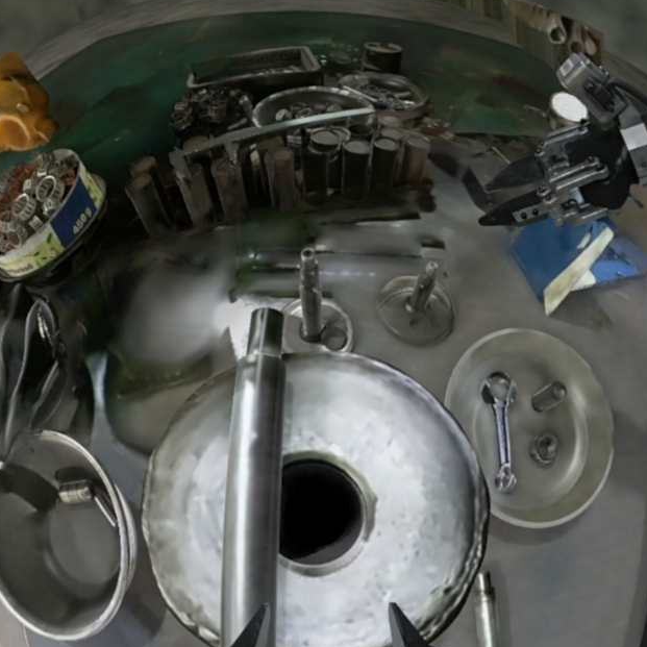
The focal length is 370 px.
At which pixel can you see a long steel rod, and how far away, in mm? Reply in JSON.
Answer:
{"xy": [260, 496], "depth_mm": 132}

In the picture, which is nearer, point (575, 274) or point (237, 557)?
point (237, 557)

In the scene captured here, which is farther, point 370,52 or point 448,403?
point 370,52

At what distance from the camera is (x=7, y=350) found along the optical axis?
311mm

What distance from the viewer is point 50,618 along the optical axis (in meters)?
0.209

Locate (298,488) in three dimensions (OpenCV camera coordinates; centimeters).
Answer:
(-1.9, 12.1, 25.1)

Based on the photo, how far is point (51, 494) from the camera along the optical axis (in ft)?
1.051

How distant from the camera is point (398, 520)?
0.146m

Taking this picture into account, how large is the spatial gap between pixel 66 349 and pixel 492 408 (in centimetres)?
52.1

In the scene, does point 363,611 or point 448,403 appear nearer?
point 363,611

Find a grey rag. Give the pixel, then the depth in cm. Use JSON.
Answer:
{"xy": [14, 350], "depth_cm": 31.9}

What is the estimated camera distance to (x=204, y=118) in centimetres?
59.1

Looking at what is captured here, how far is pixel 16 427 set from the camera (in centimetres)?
27.1

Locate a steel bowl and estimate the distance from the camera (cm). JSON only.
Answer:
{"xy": [63, 566], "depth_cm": 28.1}

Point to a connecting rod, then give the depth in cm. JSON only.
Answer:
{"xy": [504, 378], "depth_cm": 38.7}

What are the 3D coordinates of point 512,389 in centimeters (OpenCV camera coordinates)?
(21.8, 7.3, 38.0)

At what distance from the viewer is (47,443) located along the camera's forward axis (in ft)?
0.977

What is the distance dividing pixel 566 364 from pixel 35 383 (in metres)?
0.620

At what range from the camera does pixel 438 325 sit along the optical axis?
426 mm

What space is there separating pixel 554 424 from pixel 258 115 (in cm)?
72.3

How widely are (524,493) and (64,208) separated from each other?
0.665 meters
